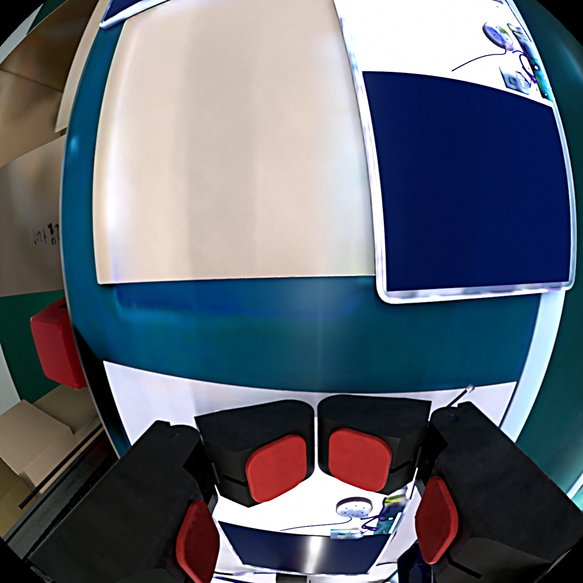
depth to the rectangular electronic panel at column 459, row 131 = 0.108 metres
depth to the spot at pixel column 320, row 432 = 0.112 metres
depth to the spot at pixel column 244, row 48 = 0.117 metres
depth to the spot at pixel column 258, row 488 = 0.089 metres
